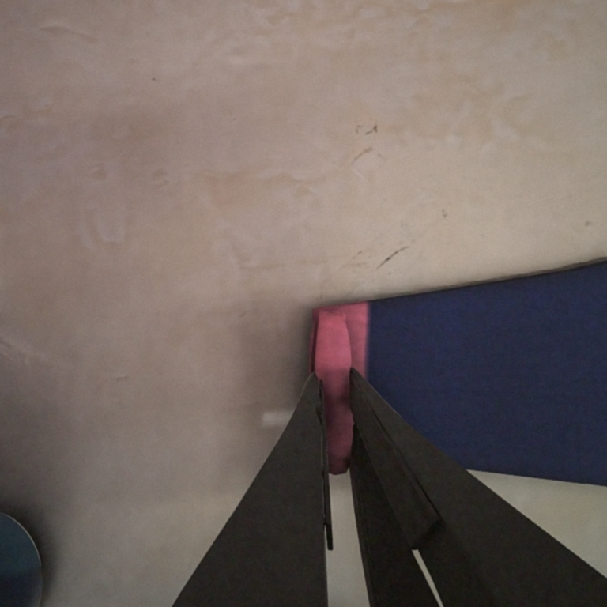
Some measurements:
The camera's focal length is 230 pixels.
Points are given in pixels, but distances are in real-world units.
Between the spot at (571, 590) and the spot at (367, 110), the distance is 14.0 centimeters.
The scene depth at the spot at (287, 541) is 2.9 centimeters.
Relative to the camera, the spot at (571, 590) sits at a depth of 2.4 centimeters.
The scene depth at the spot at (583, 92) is 10.0 centimeters.
